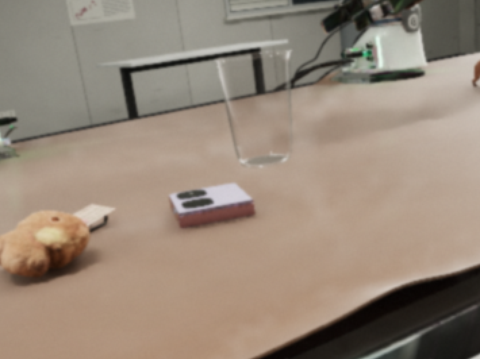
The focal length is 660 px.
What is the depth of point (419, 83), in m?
1.509
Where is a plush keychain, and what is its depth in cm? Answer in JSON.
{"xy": [60, 239], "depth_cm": 54.0}
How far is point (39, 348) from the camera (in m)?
0.420
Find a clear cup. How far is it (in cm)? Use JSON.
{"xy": [258, 134], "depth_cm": 82.4}
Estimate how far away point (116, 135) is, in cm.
129.3
